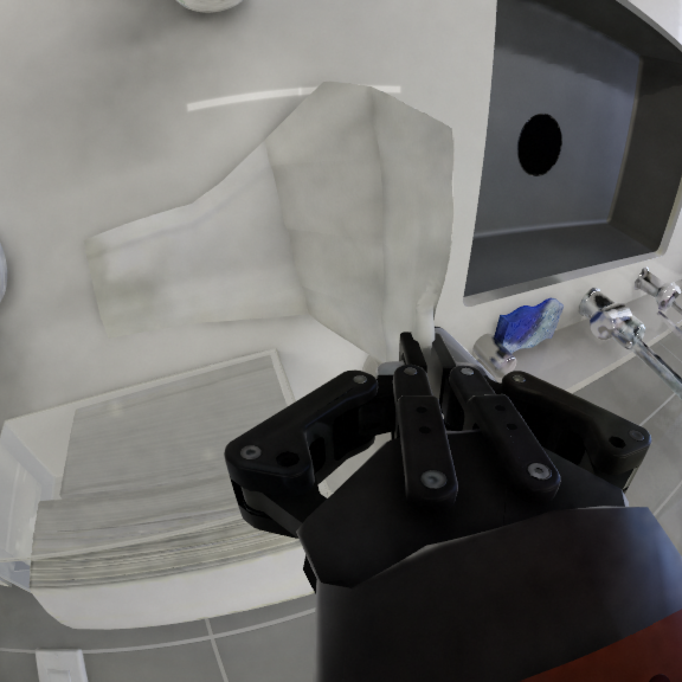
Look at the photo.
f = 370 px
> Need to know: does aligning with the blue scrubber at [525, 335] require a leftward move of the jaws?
No
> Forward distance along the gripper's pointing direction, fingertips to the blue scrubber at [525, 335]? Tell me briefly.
26.4 centimetres along the approach axis.
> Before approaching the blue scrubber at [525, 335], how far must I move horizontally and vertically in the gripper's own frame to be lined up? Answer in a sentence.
Go 19.4 centimetres right and 10.7 centimetres down.
